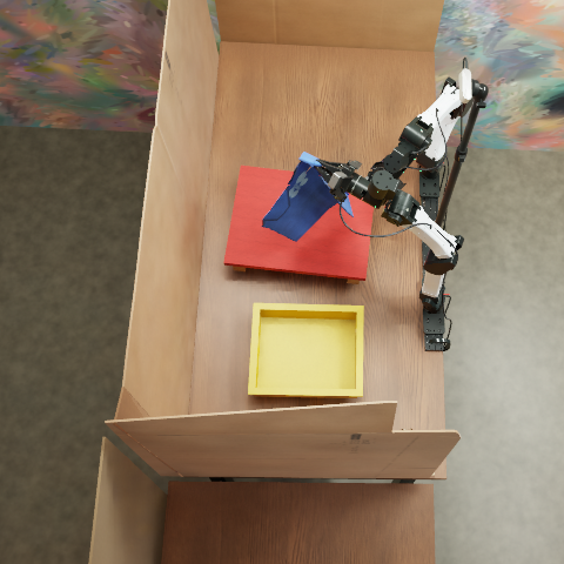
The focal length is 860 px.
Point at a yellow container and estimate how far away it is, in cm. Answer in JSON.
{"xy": [313, 364], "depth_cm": 274.7}
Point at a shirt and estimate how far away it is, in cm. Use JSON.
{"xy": [309, 189], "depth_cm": 252.6}
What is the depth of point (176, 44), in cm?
242.8
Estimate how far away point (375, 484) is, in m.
2.625
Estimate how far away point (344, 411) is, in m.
1.913
